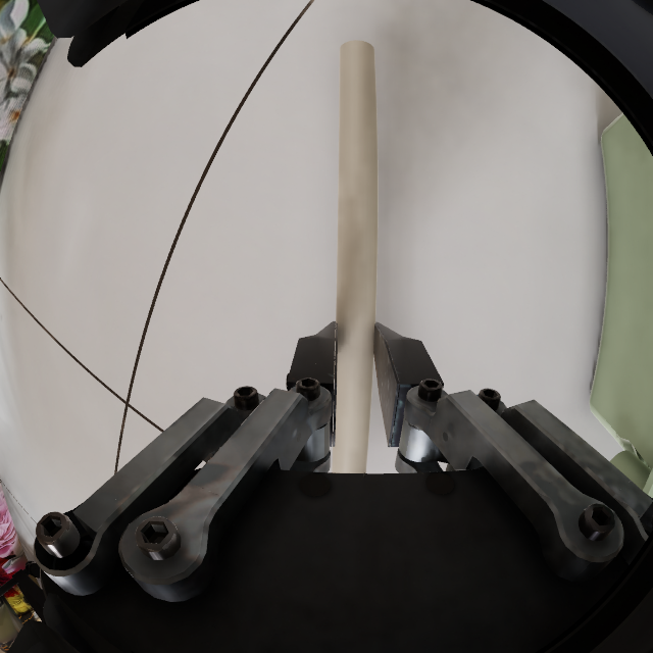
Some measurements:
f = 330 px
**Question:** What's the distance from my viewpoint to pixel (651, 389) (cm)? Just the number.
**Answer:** 9.6

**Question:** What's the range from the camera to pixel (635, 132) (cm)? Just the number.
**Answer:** 9.3

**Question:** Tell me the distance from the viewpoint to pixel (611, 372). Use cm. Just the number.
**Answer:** 13.5

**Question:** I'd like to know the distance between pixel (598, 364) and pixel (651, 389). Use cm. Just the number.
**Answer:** 6.0

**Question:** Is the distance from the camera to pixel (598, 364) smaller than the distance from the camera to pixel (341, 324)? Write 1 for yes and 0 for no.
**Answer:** 0

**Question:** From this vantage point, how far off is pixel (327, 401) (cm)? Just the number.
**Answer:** 6.8

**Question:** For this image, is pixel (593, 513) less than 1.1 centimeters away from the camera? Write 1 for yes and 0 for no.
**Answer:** 0

